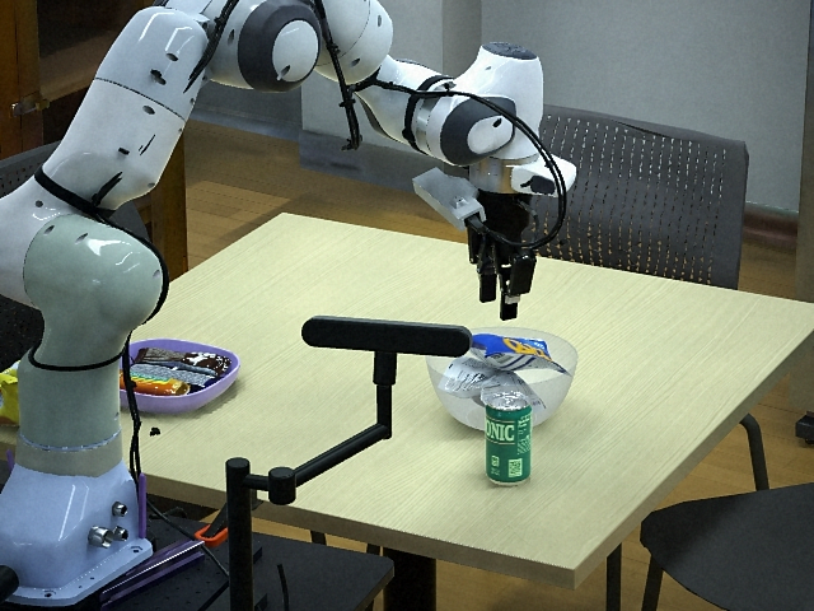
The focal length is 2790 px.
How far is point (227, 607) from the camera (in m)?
3.063
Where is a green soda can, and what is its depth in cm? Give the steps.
Pixel: (506, 456)
Endpoints: (508, 392), (508, 484)
Apparent size = 484 - 392 = 92 px
Physical size: about 11.5 cm
Depth = focal length * physical size / apparent size = 2790 * 11.5 / 92 = 348.8 cm
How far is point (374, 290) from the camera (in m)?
4.076
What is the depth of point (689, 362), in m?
3.820
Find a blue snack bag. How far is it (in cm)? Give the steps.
Pixel: (525, 349)
Endpoints: (515, 371), (519, 337)
Apparent size = sqrt((519 - 515)^2 + (371 - 337)^2) = 34 px
Physical size: about 4.6 cm
Depth = focal length * physical size / apparent size = 2790 * 4.6 / 34 = 377.5 cm
